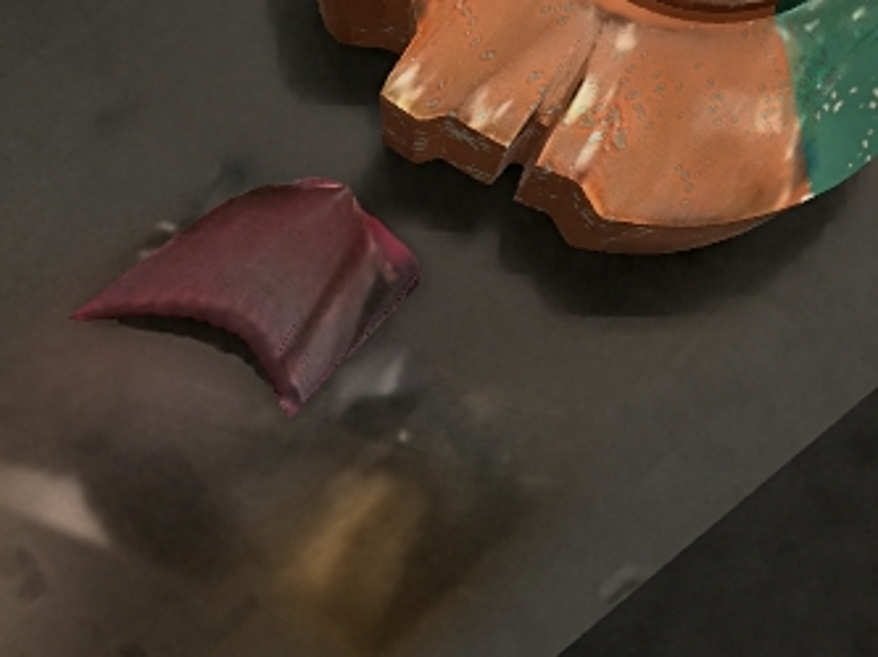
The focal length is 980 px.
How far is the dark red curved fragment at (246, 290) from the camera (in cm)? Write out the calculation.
Physical size ≈ 15.7 cm
Edges: (187, 229), (328, 376)
Size in pixels = sqrt((328 - 187)^2 + (376 - 229)^2) = 204 px
Depth = focal length * physical size / size in pixels = 980 * 15.7 / 204 = 75.4 cm
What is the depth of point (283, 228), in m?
0.739
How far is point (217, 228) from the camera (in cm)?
74.9
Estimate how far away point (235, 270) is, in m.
0.741
